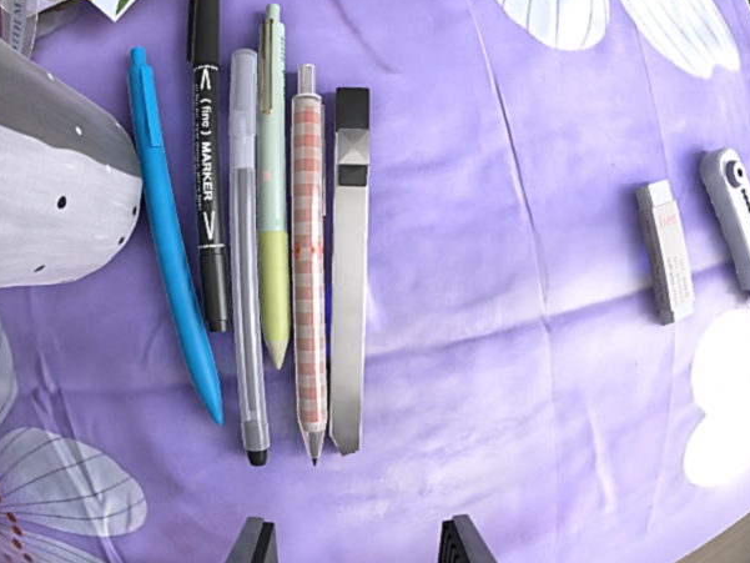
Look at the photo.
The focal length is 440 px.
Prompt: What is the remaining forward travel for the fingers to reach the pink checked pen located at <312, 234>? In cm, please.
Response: 4.0 cm

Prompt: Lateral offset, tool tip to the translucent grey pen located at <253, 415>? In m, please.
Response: 0.034 m to the left

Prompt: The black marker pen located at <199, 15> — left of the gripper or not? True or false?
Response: True

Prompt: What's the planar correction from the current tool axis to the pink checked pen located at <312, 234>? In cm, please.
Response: 1.4 cm to the left and 8.7 cm up

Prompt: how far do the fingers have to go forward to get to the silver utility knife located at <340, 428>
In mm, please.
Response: 42 mm

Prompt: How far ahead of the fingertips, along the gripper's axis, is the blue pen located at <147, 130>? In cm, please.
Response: 4.1 cm

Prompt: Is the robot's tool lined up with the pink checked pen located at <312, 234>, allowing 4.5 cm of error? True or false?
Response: False

